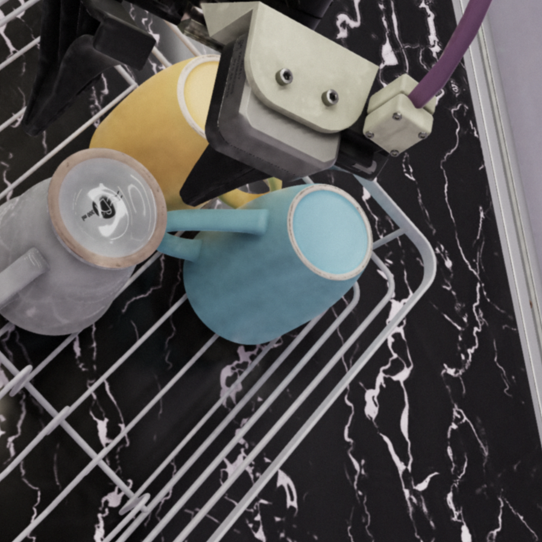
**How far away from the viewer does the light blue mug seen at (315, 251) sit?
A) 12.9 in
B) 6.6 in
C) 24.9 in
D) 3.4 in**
C

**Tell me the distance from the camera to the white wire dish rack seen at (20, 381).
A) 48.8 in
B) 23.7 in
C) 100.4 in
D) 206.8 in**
B

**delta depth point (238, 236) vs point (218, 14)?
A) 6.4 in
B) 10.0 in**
B

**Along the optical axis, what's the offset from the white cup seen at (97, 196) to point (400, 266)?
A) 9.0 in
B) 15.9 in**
A

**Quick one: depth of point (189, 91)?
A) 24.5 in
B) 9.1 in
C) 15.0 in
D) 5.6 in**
A

